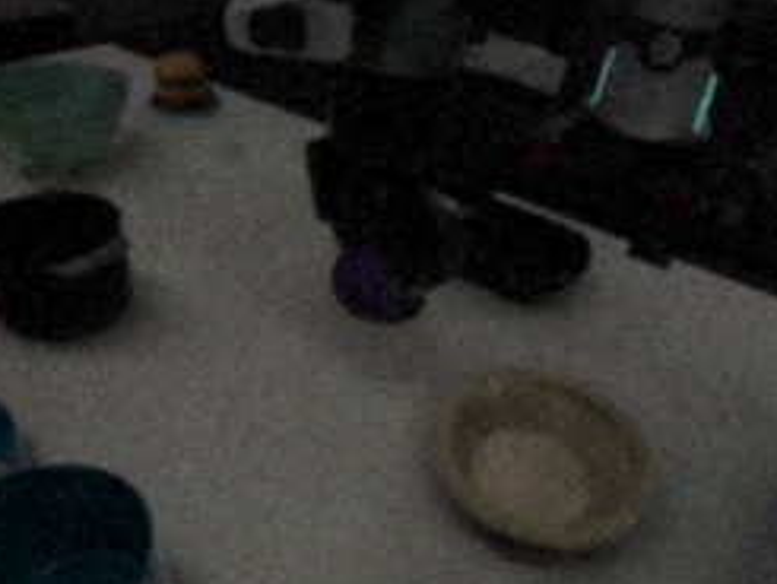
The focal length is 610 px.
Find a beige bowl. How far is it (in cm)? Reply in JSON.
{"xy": [537, 452], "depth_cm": 47.1}
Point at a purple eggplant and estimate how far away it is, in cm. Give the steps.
Location: (359, 280)
Endpoints: (367, 231), (367, 319)
Apparent span = 319 - 231 = 88 px
Actual span ≈ 6.2 cm
Distance = focal length × actual span / apparent span = 610 × 6.2 / 88 = 43.0 cm
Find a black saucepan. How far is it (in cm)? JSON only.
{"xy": [20, 252], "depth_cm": 53.1}
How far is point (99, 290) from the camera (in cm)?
48.7
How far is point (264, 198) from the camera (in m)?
0.72
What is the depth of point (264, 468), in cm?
43.3
